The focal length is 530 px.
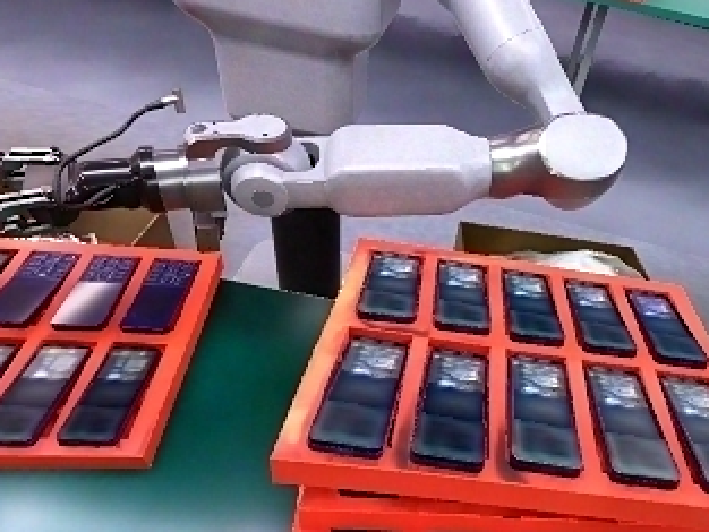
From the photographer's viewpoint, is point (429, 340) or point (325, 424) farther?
point (429, 340)

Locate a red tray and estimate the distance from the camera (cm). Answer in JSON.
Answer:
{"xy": [291, 442], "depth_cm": 38.6}

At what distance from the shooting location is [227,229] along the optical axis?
77.12 inches

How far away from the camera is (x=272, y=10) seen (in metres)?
0.73

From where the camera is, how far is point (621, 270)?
3.213ft

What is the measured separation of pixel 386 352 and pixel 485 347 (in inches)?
3.52

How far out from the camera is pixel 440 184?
0.57 m

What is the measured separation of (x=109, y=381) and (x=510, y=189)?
48.0cm

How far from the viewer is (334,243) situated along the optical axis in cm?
107.7

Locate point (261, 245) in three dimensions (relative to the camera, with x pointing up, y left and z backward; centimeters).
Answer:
(5.1, 21.9, -151.8)

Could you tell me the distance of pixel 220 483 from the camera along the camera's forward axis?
579 millimetres

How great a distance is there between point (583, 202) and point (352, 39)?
37.0 cm

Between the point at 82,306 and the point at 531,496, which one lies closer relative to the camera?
the point at 531,496

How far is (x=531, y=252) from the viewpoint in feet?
3.84

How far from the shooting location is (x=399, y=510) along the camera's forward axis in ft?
1.27

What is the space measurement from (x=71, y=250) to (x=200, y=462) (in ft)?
1.16

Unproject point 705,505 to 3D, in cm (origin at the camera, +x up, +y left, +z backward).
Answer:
(-17.2, -25.0, -32.7)

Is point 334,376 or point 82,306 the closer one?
point 334,376
